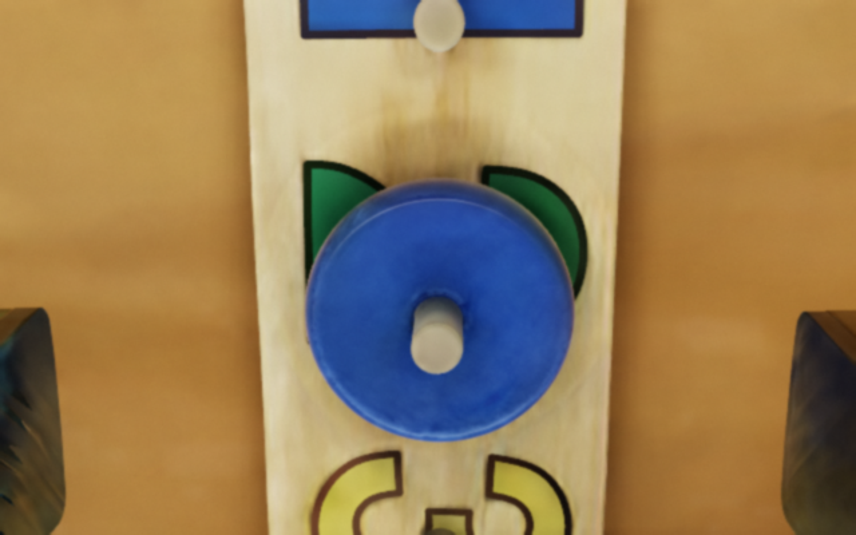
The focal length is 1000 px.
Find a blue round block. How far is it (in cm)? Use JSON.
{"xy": [421, 226], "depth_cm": 13.5}
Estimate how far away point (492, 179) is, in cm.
14.5
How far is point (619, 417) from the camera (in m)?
0.166
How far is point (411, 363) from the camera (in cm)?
14.0
